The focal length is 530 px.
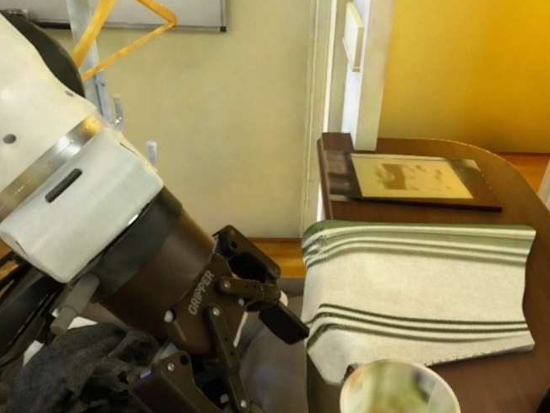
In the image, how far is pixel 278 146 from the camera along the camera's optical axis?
224.2 cm

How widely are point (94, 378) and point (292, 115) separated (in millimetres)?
1497

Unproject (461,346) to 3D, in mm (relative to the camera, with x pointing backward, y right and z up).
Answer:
(-547, 201, -150)

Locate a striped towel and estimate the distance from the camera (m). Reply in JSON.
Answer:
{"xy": [436, 322], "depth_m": 0.574}

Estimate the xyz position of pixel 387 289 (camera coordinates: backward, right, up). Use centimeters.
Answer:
(-61.7, 13.4, -9.8)

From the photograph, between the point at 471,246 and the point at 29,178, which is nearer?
the point at 29,178

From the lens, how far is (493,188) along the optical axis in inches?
33.09

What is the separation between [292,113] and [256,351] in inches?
50.58

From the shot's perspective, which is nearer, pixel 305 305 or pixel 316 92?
pixel 305 305

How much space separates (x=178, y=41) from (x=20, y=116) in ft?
6.068

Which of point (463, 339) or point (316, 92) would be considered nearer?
point (463, 339)

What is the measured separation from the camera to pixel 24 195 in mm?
268

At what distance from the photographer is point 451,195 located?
31.71 inches

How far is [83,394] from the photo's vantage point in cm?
85.9

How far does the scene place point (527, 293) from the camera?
63.1 cm

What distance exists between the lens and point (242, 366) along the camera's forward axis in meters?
1.118

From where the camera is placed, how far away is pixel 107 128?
290 millimetres

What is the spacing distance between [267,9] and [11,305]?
1.806 meters
